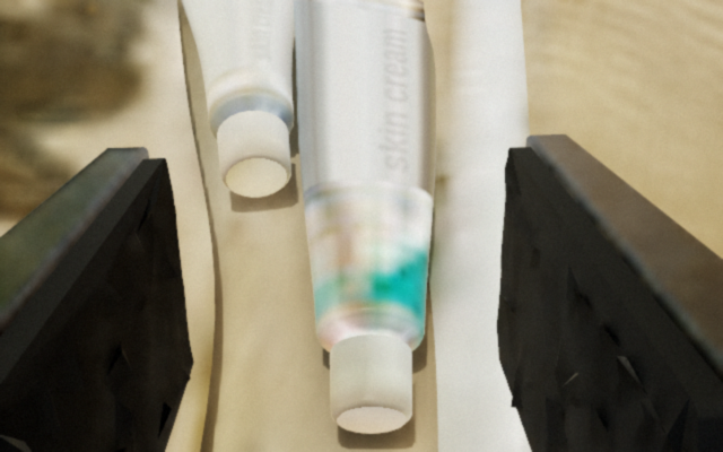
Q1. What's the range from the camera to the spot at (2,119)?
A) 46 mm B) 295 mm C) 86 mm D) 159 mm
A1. D)

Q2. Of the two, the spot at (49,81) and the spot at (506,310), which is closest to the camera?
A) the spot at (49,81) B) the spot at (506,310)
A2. B)

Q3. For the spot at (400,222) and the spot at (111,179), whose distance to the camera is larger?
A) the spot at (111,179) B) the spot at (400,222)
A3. B)

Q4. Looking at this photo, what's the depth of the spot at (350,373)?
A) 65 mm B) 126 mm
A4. B)

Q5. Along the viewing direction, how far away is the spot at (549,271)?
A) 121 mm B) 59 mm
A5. B)

